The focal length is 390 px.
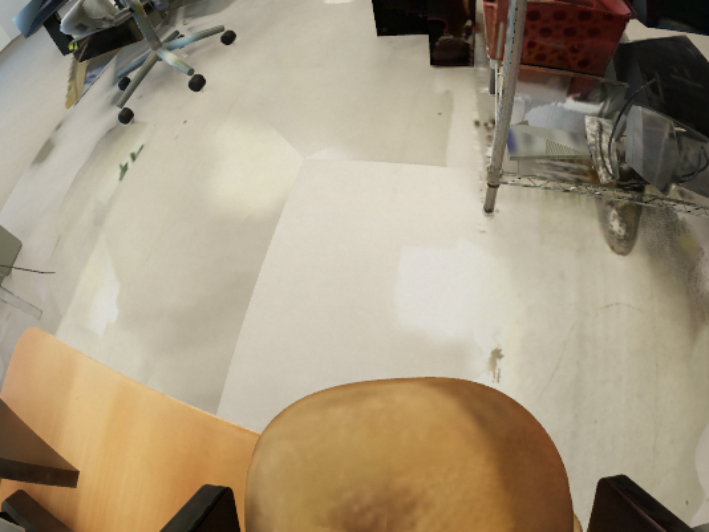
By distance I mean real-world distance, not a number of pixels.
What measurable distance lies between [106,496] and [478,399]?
0.511 ft

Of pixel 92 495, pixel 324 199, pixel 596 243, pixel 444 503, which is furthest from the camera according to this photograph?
pixel 324 199

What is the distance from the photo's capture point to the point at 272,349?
759 mm

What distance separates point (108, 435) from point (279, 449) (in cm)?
11.0

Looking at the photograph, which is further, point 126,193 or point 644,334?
point 126,193

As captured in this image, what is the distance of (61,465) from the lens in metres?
0.12

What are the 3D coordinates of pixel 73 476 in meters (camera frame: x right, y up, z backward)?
(-0.128, -0.092, -0.122)

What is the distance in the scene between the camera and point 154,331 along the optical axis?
0.84 m

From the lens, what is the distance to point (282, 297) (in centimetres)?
81.0

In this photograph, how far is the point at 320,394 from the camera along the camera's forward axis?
90 mm

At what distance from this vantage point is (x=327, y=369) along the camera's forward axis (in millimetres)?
719

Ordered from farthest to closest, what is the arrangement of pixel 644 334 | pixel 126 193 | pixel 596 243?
pixel 126 193 > pixel 596 243 > pixel 644 334

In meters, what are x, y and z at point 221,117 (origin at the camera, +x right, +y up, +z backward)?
(-0.452, 0.491, -1.171)

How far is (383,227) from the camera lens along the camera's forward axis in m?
0.84

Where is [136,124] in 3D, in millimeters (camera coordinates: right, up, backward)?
(-880, 557, -1300)

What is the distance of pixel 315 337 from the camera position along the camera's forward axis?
754 millimetres

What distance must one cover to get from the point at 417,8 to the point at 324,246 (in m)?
0.93

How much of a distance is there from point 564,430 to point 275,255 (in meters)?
0.70

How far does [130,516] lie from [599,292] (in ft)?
2.67

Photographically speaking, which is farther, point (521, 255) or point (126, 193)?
point (126, 193)

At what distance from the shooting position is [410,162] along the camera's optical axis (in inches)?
36.12

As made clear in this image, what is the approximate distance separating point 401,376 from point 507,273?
29.6 cm

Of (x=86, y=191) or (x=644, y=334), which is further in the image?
(x=86, y=191)
